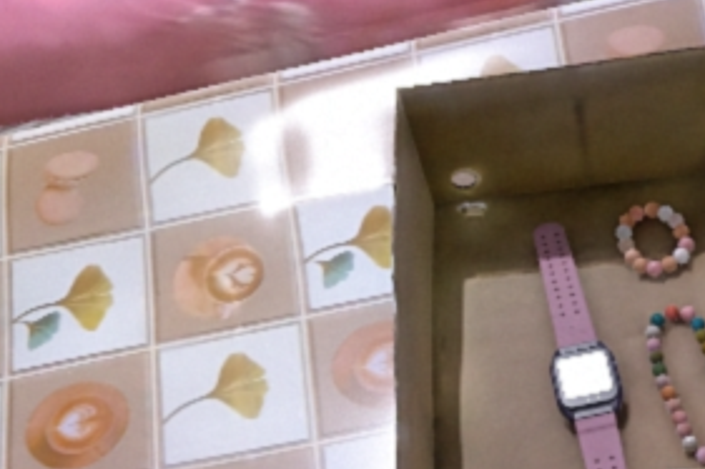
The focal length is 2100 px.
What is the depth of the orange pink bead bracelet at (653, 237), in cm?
137.9
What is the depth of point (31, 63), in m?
1.574
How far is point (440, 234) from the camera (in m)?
1.403
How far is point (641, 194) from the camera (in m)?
1.388
